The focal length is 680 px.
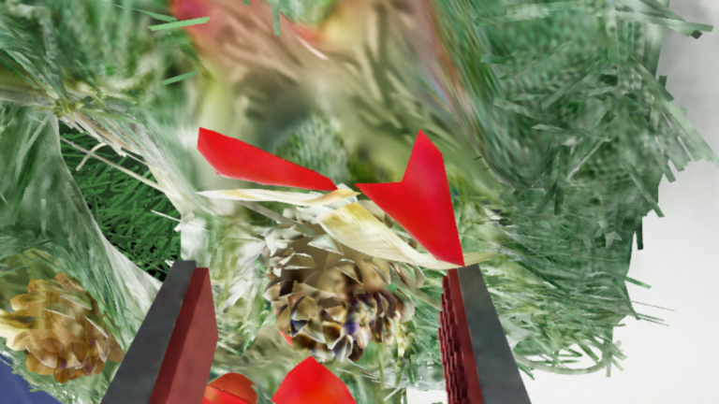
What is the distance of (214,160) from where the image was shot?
5.66 inches

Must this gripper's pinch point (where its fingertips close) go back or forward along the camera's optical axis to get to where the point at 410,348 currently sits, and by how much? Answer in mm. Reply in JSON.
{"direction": "forward", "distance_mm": 37}

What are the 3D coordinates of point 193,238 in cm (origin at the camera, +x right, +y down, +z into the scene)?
(-4.6, 1.0, 18.9)

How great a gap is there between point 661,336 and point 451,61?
0.520ft

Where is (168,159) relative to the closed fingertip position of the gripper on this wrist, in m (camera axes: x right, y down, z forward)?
(-0.043, -0.034, 0.022)

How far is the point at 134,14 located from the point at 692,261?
0.176 m

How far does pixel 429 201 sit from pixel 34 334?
20.2cm

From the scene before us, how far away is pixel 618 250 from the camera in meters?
0.149

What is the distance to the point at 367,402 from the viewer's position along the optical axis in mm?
254

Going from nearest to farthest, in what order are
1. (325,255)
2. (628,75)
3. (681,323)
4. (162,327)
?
1. (628,75)
2. (162,327)
3. (325,255)
4. (681,323)

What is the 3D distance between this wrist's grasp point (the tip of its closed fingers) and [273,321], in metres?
0.073

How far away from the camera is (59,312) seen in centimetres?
24.8

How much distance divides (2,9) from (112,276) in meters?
0.107

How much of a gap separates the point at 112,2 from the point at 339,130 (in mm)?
61

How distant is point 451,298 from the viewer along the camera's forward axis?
144mm

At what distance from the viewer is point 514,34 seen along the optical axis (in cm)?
10.7

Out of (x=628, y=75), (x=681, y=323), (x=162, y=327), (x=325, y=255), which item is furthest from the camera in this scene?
(x=681, y=323)

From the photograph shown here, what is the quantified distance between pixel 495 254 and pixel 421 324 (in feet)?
0.178

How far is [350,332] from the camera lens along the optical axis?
155mm

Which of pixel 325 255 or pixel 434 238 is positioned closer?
pixel 434 238

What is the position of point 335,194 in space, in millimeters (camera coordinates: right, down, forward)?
(-4, -1, 126)

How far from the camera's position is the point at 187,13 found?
0.159 meters

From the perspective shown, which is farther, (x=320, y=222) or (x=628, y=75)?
(x=320, y=222)

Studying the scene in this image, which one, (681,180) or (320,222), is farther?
(681,180)

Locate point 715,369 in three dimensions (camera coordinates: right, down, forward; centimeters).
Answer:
(12.5, 5.9, 23.8)

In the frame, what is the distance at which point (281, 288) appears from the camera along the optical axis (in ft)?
0.504

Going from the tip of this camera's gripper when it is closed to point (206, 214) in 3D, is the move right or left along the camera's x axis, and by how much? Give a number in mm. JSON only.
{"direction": "left", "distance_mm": 34}
